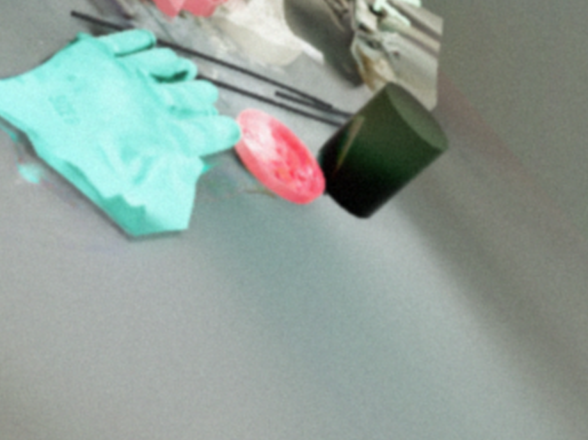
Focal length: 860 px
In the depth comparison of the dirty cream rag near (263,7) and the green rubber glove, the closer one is the green rubber glove.
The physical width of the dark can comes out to 87 millimeters.
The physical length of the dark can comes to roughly 137 millimeters.
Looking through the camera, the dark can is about 848 millimeters away.
